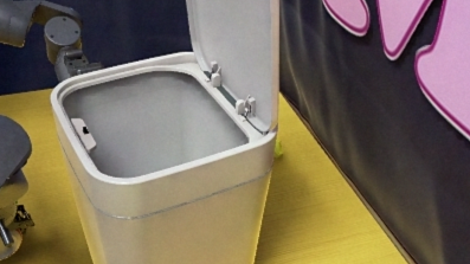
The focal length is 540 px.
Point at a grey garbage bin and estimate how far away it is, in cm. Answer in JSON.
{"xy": [191, 118], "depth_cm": 78.5}
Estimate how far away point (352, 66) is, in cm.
75.1
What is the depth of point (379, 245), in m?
0.87
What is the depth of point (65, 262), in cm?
82.5
